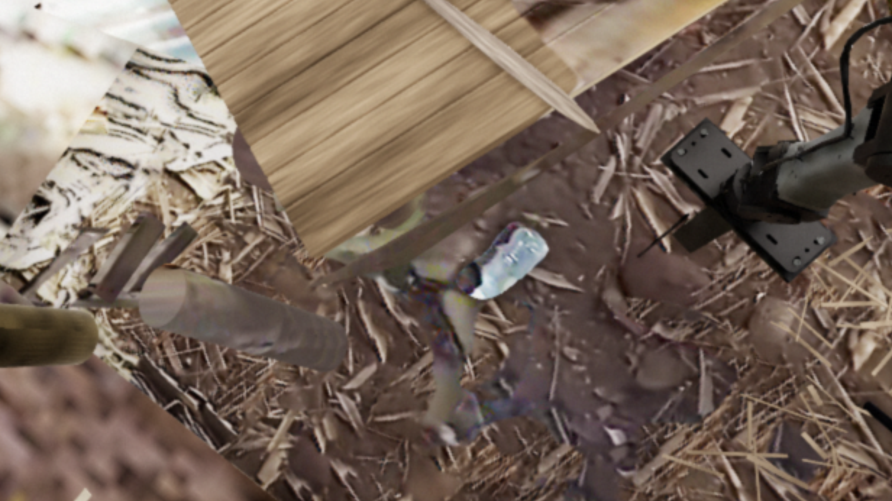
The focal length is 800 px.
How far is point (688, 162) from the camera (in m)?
1.02
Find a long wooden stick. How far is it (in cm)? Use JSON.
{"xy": [510, 64], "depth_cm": 85.5}
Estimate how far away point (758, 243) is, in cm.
98.1
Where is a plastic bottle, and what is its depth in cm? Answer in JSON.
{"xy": [503, 259], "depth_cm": 140.7}
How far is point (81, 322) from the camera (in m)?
1.44
